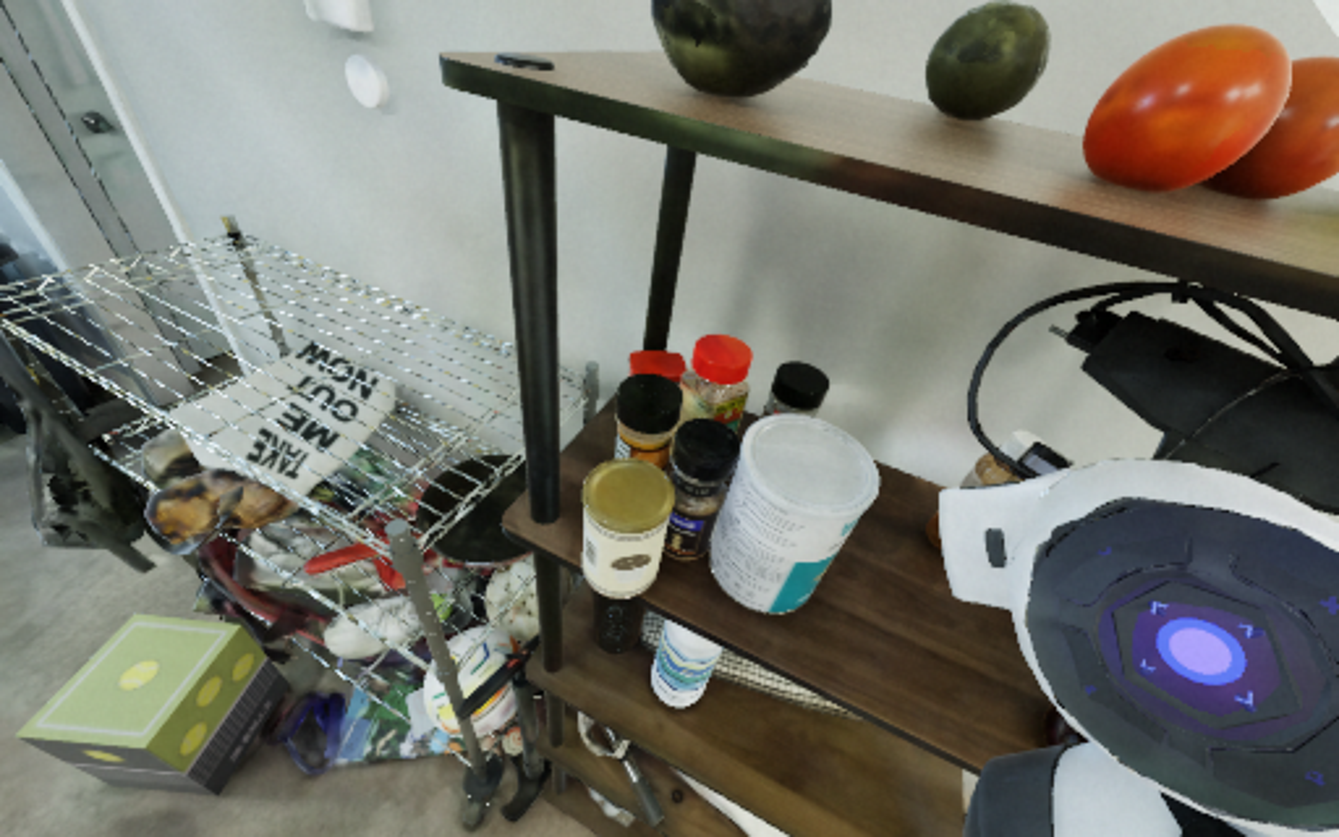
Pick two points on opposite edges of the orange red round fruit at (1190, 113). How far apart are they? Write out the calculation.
True size ≈ 5.3 cm
Opposite edges: (1149, 52), (1226, 167)
Size in the image = √((1226 - 1149)² + (167 - 52)²) = 138 px
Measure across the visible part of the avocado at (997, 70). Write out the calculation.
True size ≈ 6.4 cm
Opposite edges: (952, 25), (1024, 97)
Size in the image = √((1024 - 952)² + (97 - 25)²) = 102 px
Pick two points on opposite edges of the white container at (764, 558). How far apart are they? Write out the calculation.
True size ≈ 9.5 cm
Opposite edges: (716, 523), (826, 570)
Size in the image = √((826 - 716)² + (570 - 523)²) = 120 px
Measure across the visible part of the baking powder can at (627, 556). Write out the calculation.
True size ≈ 6.2 cm
Opposite edges: (583, 551), (659, 560)
Size in the image = √((659 - 583)² + (560 - 551)²) = 77 px
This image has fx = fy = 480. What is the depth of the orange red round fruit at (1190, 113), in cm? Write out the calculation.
Depth = focal length · true size / size in the image = 480 · 5.3 / 138 = 18.4 cm
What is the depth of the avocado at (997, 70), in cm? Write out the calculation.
Depth = focal length · true size / size in the image = 480 · 6.4 / 102 = 30.1 cm
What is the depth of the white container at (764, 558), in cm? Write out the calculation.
Depth = focal length · true size / size in the image = 480 · 9.5 / 120 = 38.0 cm
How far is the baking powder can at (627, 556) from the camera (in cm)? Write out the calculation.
Depth = focal length · true size / size in the image = 480 · 6.2 / 77 = 38.6 cm
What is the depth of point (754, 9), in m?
0.203
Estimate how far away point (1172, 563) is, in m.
0.119
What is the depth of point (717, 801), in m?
0.847
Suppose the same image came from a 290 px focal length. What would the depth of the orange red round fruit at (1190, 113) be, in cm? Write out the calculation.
Depth = focal length · true size / size in the image = 290 · 5.3 / 138 = 11.1 cm
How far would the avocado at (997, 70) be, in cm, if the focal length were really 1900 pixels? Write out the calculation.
Depth = focal length · true size / size in the image = 1900 · 6.4 / 102 = 119.2 cm
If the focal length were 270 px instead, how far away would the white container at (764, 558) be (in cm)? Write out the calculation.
Depth = focal length · true size / size in the image = 270 · 9.5 / 120 = 21.4 cm
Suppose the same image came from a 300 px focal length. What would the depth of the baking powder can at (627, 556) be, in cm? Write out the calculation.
Depth = focal length · true size / size in the image = 300 · 6.2 / 77 = 24.2 cm
